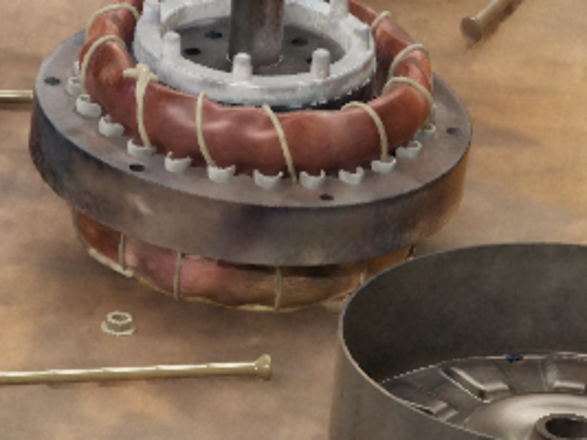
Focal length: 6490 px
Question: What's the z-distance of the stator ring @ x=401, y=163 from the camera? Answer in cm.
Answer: 199

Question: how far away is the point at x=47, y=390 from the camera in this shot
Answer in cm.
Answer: 194

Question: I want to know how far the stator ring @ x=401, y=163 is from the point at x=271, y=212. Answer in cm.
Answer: 5

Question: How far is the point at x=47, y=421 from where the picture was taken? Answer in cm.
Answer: 192

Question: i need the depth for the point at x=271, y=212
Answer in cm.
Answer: 196

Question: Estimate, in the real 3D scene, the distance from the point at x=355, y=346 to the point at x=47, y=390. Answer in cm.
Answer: 10

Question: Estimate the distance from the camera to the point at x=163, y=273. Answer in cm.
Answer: 199

